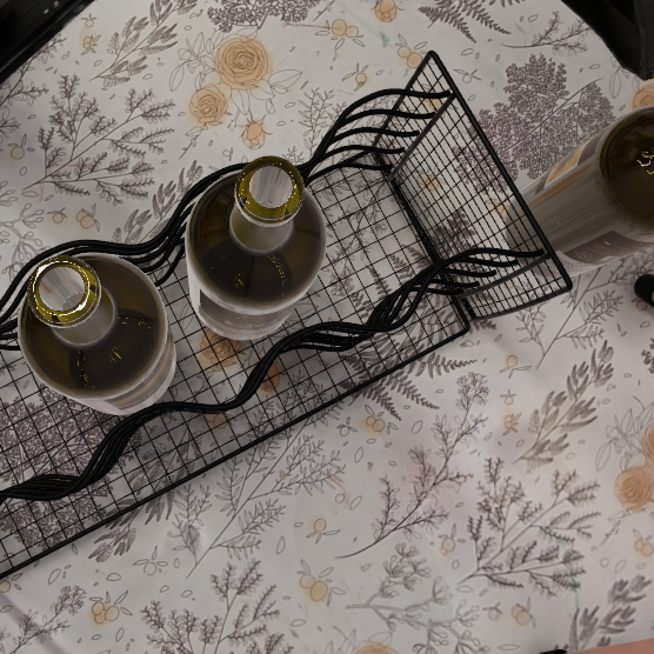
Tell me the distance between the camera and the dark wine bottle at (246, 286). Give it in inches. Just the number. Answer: 20.1
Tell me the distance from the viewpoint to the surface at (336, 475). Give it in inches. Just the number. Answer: 28.1
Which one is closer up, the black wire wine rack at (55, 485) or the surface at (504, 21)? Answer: black wire wine rack at (55, 485)
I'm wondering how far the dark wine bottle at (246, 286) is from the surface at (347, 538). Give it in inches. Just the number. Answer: 10.4
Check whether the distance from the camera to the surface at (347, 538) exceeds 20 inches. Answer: Yes.
